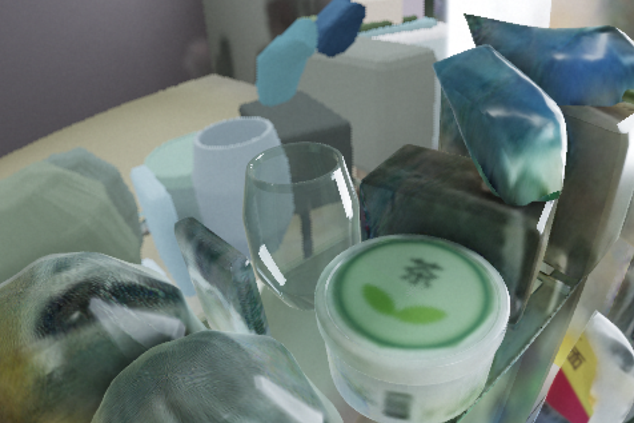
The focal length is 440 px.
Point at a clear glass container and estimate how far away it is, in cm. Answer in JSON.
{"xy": [287, 254], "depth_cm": 23.8}
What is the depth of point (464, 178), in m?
0.269
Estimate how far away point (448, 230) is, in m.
0.253
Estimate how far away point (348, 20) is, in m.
0.266
